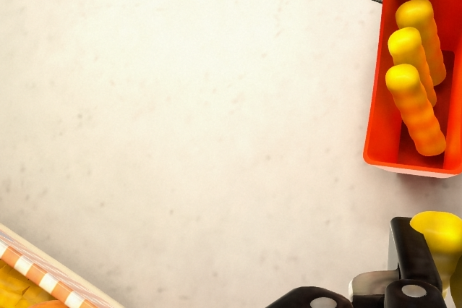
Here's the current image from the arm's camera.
To be level with the yellow toy fry located at 399,81, the gripper must still advance 3.4 inches.
In the end effector frame, the vertical misalignment between the approach axis and the yellow toy fry located at 399,81 is 1.2 inches up.
